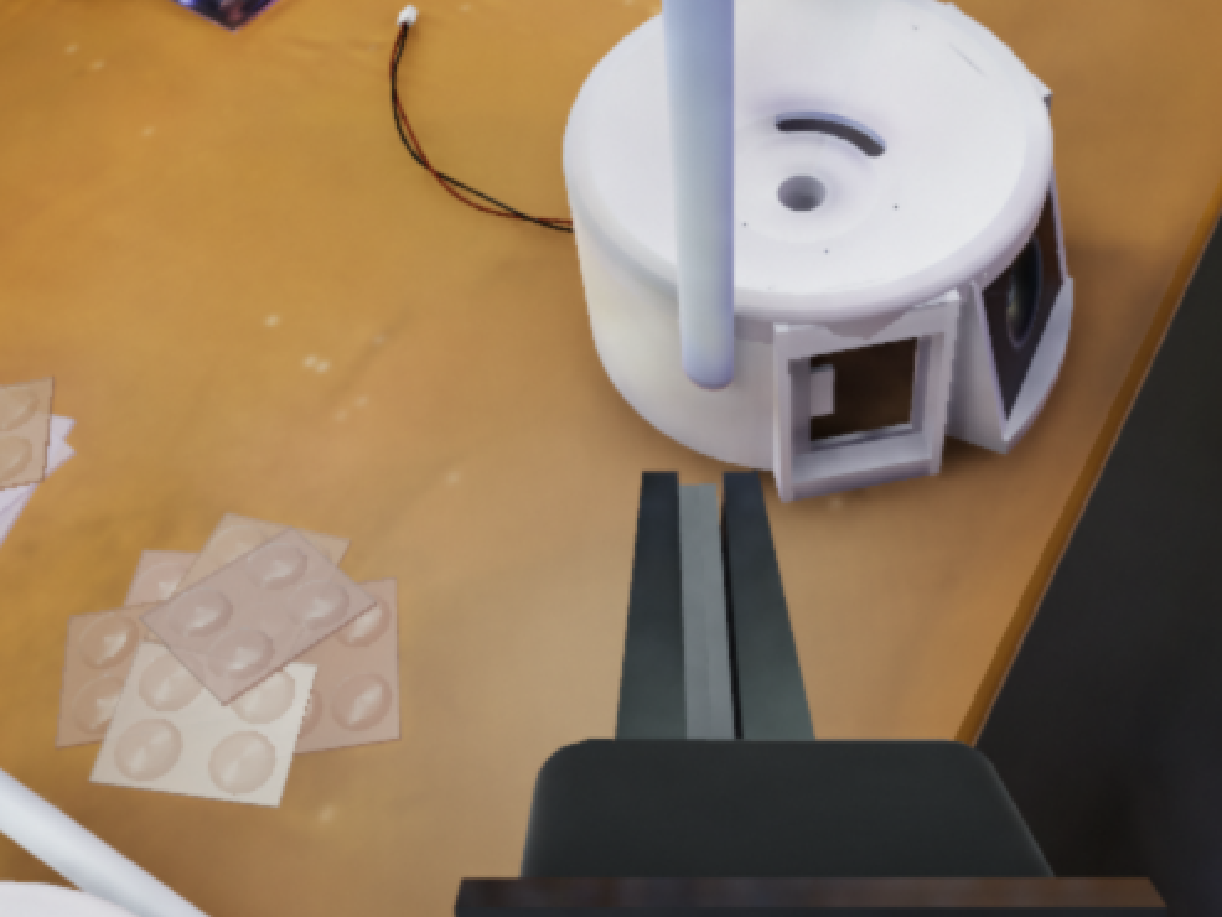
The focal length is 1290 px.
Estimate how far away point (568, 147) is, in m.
0.259
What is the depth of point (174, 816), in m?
0.243
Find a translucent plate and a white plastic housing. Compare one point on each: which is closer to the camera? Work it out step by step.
Translucent plate: at (197, 625), depth ≈ 24.7 cm
White plastic housing: at (829, 130), depth ≈ 31.7 cm
Compare the depths: 24.7 < 31.7
Closer to the camera: translucent plate
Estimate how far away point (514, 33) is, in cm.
36.0
